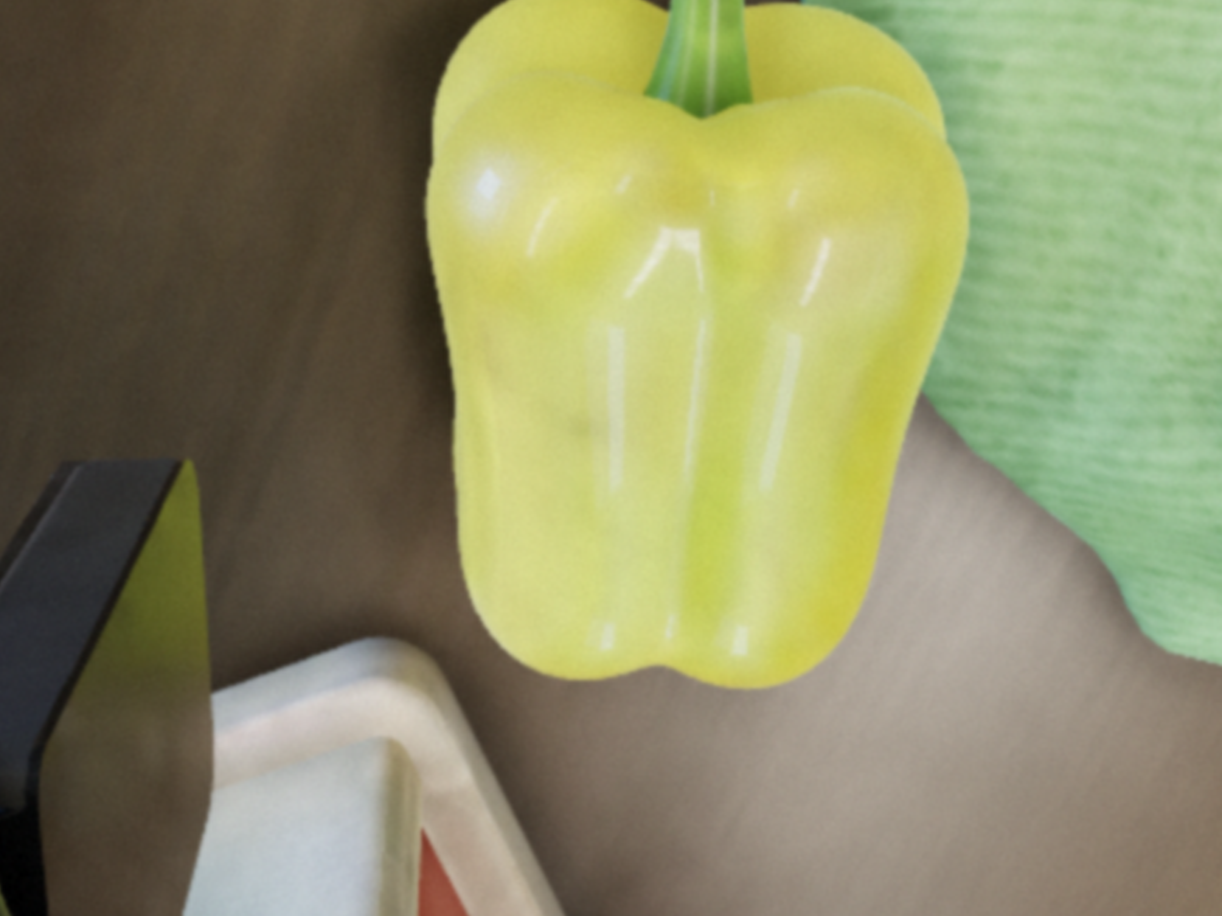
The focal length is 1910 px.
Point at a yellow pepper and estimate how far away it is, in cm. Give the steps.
Pixel: (655, 276)
Edge pixels: (433, 265), (962, 265)
Size in the image = 962 - 433 = 529 px
Actual size ≈ 4.1 cm
Depth = focal length * actual size / size in the image = 1910 * 4.1 / 529 = 14.8 cm
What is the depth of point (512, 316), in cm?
14.7
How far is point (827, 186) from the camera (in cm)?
14.2
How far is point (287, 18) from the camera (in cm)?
18.1
